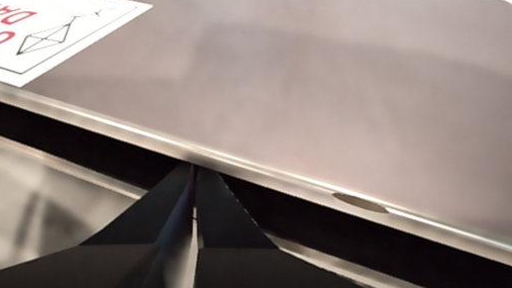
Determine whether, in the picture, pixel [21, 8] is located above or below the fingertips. Above.
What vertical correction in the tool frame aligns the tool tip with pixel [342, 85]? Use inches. 0.9 inches up.
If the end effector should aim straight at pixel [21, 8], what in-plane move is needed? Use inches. 3.9 inches left and 2.0 inches up.
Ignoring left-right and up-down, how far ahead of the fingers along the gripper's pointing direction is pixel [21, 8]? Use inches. 3.2 inches.
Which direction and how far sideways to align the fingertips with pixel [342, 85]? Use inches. 2.2 inches right.
